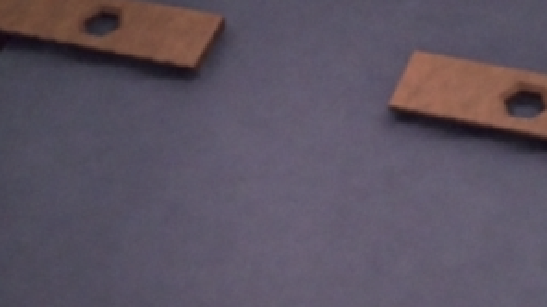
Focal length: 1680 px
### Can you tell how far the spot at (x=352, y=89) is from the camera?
31.9cm.

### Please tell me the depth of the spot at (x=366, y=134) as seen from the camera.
31.1cm.

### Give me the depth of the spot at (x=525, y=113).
30.8cm.

